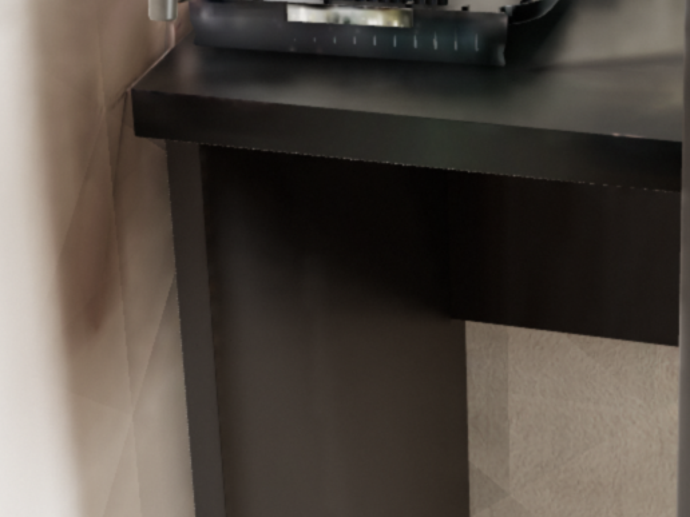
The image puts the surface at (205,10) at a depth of 1.28 meters.
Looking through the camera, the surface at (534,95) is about 1.22 meters away.
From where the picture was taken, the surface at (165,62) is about 1.28 meters away.
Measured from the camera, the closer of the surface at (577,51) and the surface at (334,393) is the surface at (577,51).
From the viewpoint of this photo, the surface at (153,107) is 1.25 meters away.
